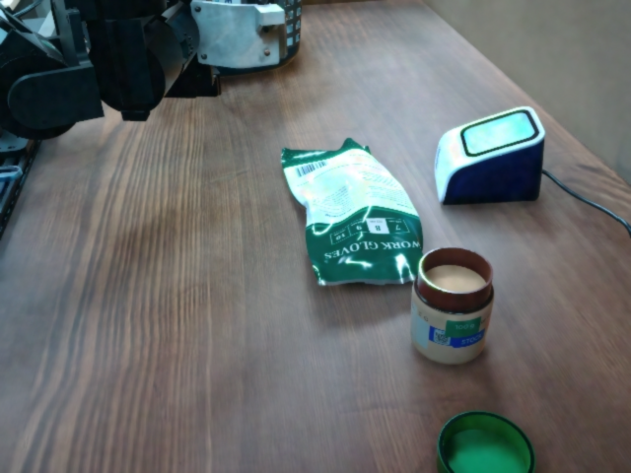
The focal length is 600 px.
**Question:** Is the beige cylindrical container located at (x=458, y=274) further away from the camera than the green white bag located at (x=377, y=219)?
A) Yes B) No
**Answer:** B

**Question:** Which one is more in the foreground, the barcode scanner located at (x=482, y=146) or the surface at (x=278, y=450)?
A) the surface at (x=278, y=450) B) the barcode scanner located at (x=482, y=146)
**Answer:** A

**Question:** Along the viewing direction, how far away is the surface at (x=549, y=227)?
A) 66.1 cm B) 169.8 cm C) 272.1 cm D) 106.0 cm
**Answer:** A

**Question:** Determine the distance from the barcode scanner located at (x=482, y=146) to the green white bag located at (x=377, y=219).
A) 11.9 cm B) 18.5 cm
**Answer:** B

